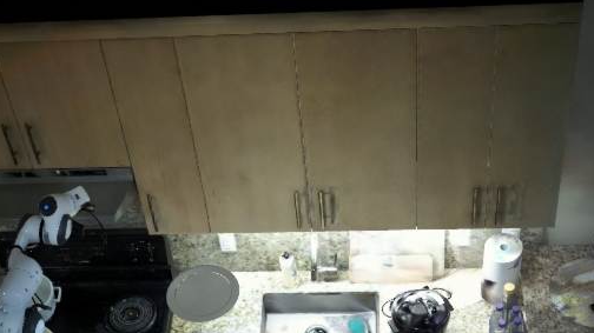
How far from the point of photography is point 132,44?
3.71 metres

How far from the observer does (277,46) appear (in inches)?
145.25

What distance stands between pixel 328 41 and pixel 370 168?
616 millimetres

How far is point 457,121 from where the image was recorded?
3.89m

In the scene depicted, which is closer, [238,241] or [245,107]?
[245,107]

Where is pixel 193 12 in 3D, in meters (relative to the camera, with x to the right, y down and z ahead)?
(-0.345, -0.516, 3.634)

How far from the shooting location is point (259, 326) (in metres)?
4.75

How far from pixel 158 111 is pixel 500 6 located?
126.3 cm

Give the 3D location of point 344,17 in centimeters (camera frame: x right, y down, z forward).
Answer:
(15.8, -49.4, 359.2)

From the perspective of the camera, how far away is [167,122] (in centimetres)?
395.7

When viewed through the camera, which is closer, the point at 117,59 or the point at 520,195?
the point at 117,59

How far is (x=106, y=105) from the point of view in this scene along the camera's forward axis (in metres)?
3.91

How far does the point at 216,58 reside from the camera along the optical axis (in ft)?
12.26

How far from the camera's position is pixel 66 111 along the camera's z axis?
394.2 centimetres

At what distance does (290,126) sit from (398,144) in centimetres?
40.3

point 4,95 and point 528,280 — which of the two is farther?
point 528,280

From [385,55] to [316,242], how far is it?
45.78 inches
